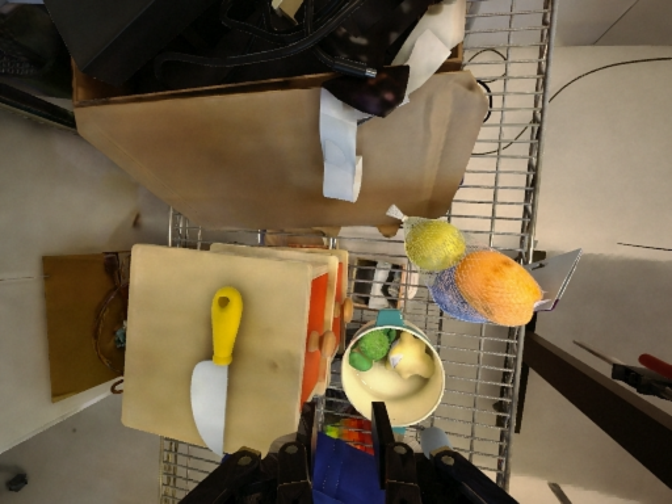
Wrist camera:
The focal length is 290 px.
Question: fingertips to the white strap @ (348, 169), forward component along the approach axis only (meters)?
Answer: ~0.067 meters

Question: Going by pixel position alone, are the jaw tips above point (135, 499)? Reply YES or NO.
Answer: YES

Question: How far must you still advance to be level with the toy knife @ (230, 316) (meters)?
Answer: ~0.035 meters

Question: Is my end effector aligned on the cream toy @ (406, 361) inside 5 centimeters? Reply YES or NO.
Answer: NO

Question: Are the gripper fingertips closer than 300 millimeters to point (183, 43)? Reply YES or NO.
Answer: NO

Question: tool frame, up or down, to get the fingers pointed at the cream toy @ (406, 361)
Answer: down

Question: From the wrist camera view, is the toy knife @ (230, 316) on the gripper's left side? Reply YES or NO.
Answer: YES

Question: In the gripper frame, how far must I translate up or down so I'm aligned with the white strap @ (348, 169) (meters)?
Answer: 0.161 meters up

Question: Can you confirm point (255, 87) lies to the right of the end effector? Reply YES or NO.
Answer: NO

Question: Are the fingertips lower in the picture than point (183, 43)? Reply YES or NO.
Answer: YES

